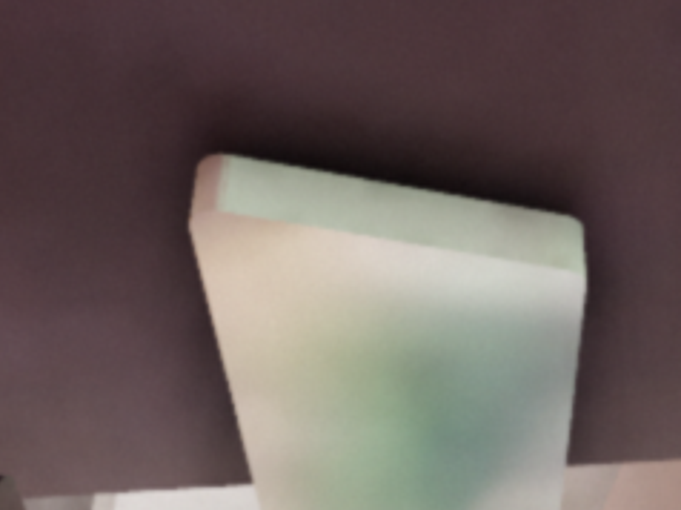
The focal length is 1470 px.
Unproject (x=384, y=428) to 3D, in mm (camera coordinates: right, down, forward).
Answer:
(4, 16, 132)

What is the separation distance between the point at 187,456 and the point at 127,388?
0.044ft

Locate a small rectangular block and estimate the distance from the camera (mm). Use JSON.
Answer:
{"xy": [347, 388], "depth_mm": 127}

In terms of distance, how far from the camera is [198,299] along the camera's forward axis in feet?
0.428

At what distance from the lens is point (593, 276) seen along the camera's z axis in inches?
4.91

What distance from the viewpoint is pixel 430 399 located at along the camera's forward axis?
0.420 feet

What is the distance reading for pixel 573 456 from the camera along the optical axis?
14.9cm

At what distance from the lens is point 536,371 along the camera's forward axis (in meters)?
0.124

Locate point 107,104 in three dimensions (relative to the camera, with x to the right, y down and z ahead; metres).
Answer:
(-0.017, -0.011, 0.111)

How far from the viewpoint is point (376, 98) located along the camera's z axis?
10.9 cm

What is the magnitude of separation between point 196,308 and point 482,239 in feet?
0.101

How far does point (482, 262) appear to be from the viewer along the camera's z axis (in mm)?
112

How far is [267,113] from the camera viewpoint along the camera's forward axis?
0.365 feet

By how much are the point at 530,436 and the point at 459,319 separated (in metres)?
0.019
